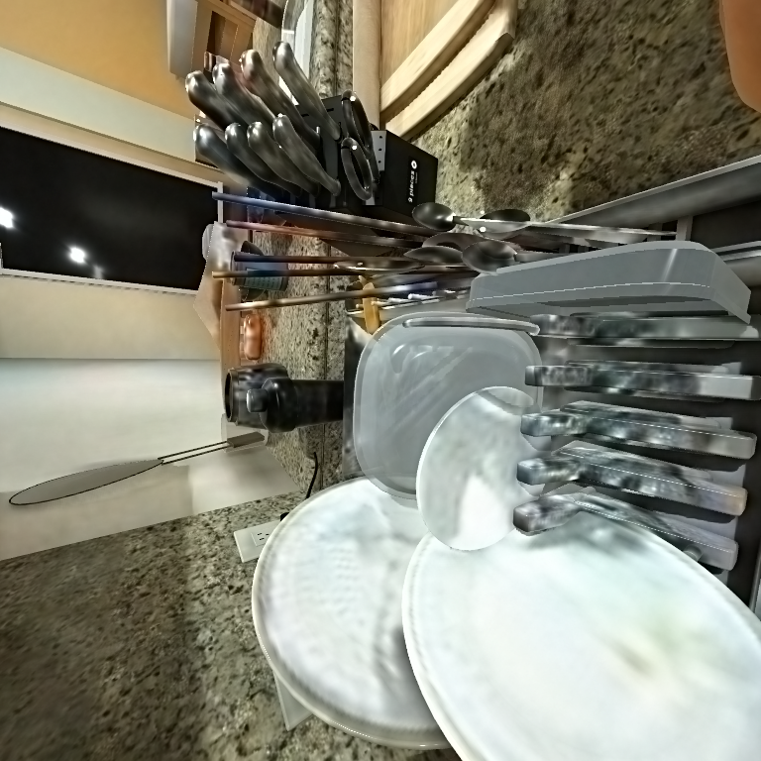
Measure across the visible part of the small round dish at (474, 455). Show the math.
Real size ≈ 12.8 cm
Opposite edges: (432, 533), (534, 400)
Size in pixels = √((534 - 432)² + (533 - 400)²) = 168 px
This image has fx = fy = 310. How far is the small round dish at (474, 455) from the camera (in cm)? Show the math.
Distance = focal length × real size / size in pixels = 310 × 12.8 / 168 = 23.6 cm
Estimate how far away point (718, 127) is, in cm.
23.0
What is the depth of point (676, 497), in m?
0.219
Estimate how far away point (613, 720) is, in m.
0.150
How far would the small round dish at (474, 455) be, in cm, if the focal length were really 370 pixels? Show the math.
Distance = focal length × real size / size in pixels = 370 × 12.8 / 168 = 28.2 cm
